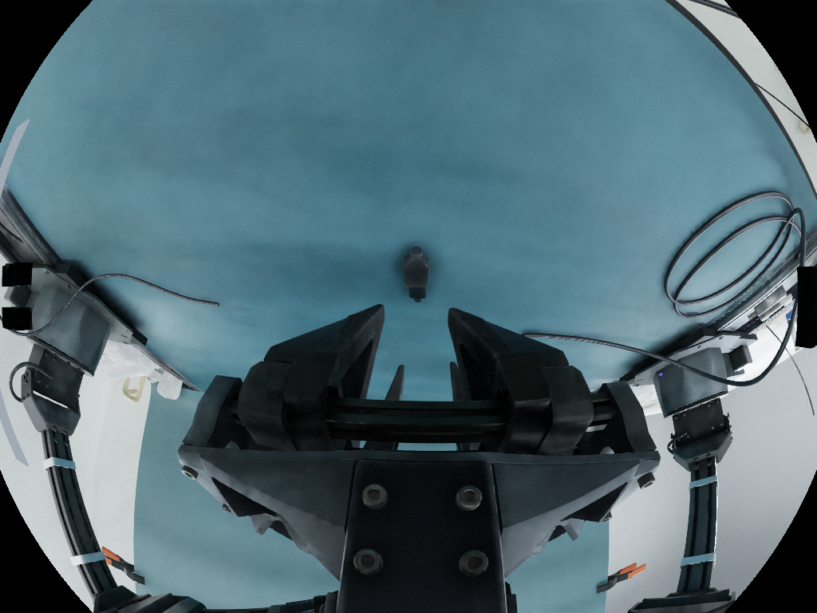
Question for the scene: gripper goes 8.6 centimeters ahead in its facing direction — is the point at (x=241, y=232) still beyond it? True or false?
false
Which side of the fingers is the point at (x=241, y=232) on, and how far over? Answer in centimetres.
12.5 left
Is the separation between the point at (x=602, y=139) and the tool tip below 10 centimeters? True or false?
false
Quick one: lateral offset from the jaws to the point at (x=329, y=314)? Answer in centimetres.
8.5 left
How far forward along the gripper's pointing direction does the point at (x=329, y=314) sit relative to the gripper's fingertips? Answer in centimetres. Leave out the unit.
9.3
